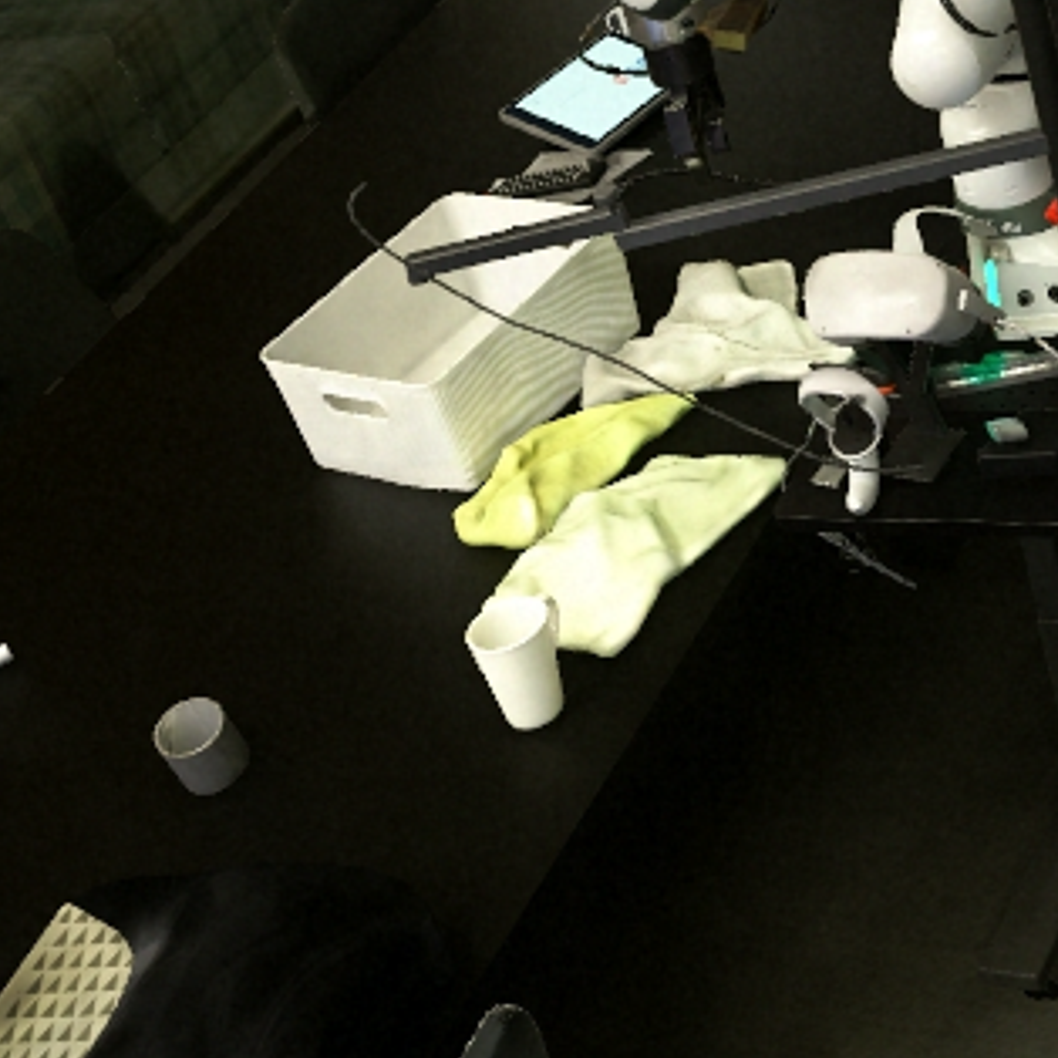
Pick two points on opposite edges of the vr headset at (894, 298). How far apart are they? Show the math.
Actual span ≈ 17.3 cm
Edges: (808, 319), (973, 279)
Span in pixels = sqrt((973 - 808)^2 + (319 - 279)^2) = 170 px
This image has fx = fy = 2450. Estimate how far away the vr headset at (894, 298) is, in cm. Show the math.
Depth = focal length * actual span / span in pixels = 2450 * 17.3 / 170 = 249.3 cm
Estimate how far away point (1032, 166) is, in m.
2.565
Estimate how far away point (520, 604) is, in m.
2.495
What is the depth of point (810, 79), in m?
3.548
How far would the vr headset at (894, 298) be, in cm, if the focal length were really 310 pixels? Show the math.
Depth = focal length * actual span / span in pixels = 310 * 17.3 / 170 = 31.5 cm
